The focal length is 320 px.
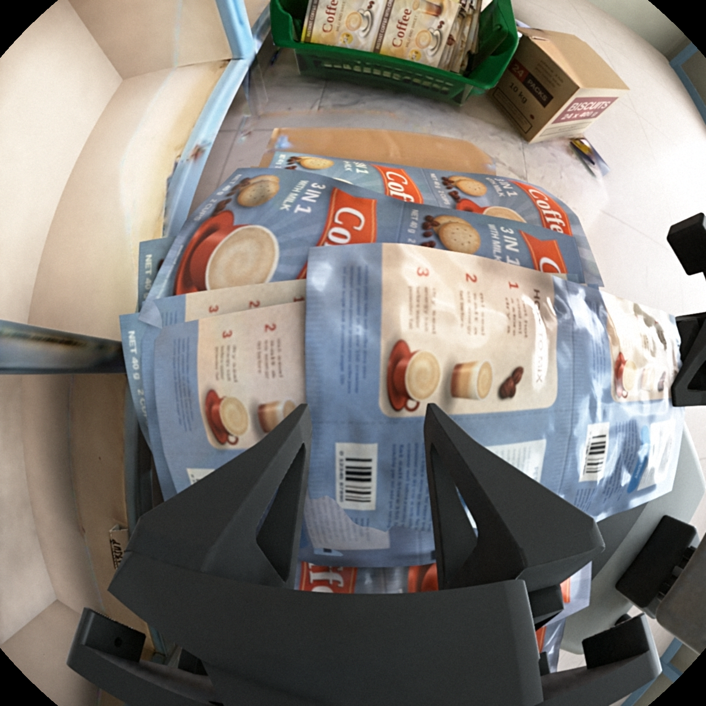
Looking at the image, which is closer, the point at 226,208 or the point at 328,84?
the point at 226,208

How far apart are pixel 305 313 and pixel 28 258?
20.73 inches

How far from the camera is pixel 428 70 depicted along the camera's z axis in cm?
39.9

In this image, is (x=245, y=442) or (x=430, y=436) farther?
(x=245, y=442)

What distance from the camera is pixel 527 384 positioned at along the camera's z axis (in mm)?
124

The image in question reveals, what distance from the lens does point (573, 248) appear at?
169 mm

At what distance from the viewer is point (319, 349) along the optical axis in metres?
0.123

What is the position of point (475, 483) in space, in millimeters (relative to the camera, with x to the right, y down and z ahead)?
(27, 28, 61)

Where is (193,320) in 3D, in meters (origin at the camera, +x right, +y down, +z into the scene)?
(-0.078, -0.016, 0.141)

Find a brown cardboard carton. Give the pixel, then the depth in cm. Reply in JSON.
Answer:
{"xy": [523, 92], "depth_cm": 44.5}

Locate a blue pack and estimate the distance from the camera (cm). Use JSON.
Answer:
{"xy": [584, 150], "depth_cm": 52.8}

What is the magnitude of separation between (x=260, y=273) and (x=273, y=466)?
103 millimetres

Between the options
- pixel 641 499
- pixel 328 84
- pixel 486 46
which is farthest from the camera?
pixel 328 84

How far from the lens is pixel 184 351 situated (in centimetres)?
13.9

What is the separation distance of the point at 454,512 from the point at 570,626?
1.847 feet

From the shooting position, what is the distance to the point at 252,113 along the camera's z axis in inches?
19.83

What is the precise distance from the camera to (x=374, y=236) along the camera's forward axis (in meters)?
0.164

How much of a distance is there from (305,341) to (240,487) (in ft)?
0.235

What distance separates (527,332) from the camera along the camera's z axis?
0.403 feet
